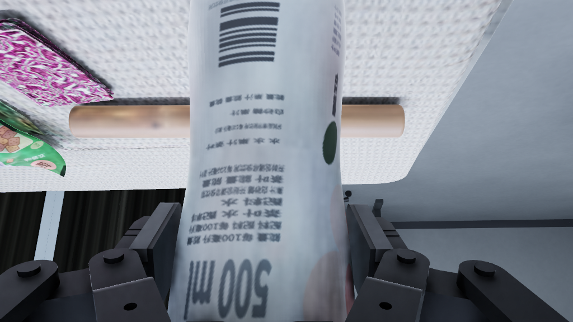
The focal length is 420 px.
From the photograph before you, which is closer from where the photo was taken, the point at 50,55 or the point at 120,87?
the point at 50,55

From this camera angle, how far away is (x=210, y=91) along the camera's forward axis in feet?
0.44

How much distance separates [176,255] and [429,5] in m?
0.17

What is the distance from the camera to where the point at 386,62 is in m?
0.26

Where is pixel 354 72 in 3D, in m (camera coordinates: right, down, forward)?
(0.044, -0.056, 0.270)

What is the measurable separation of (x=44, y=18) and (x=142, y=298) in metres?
0.19

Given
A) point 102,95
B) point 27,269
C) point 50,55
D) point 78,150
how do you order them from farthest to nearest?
point 78,150
point 102,95
point 50,55
point 27,269

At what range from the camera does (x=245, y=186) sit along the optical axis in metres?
0.12

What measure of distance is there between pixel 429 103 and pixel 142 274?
10.32 inches

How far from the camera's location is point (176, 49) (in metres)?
0.24

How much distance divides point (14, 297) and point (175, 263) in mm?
44

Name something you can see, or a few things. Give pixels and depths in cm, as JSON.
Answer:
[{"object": "brown wooden rolling pin", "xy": [96, 124], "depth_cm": 30.1}, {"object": "pink patterned rectangle", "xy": [26, 64], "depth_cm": 24.9}]

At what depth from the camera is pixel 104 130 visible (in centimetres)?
30.3

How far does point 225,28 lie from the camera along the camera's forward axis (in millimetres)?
136

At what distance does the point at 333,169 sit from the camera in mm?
135

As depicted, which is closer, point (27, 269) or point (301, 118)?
point (27, 269)

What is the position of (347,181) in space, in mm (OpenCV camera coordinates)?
(77, 26, 528)

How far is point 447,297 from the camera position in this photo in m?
0.10
